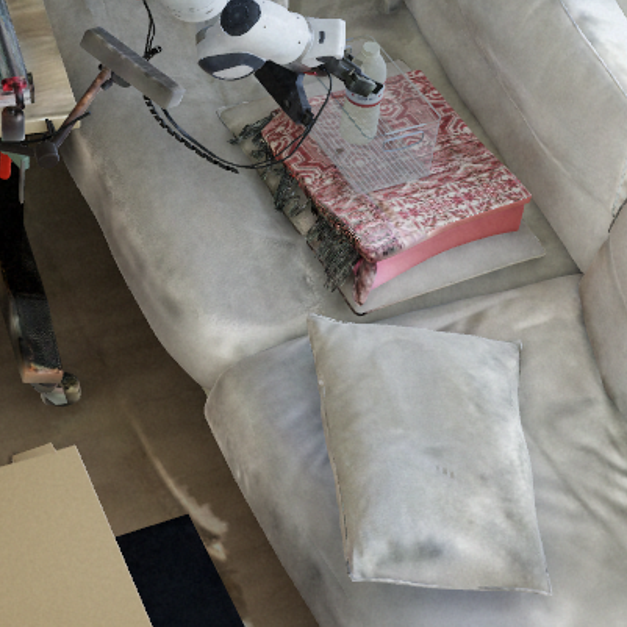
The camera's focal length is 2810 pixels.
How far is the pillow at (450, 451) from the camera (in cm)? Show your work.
Actual size: about 31.4 cm
Edges: (331, 466), (525, 442)
Apparent size = sqrt((525 - 331)^2 + (466 - 442)^2) = 195 px
Distance = focal length * actual size / apparent size = 2810 * 31.4 / 195 = 452.5 cm
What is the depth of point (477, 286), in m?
4.823
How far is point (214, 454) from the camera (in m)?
4.987
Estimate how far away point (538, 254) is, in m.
4.830
